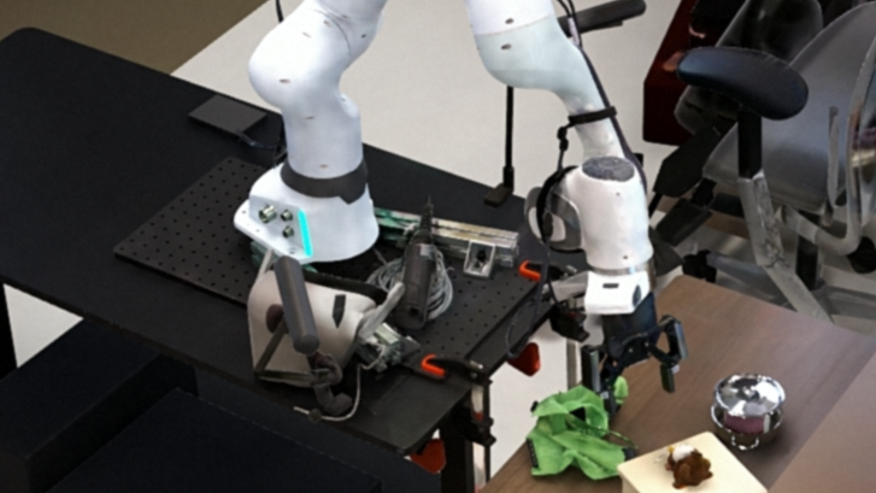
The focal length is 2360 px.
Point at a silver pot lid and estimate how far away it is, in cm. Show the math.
Location: (746, 393)
Endpoints: (713, 395), (784, 395)
Apparent size = 784 - 713 = 71 px
Real size ~ 9.9 cm
Depth = focal length * real size / apparent size = 2360 * 9.9 / 71 = 329.1 cm
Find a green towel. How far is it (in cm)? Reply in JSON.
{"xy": [548, 452], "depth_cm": 332.1}
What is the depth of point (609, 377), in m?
3.131
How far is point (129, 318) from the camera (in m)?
3.493
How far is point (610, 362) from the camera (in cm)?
315.3
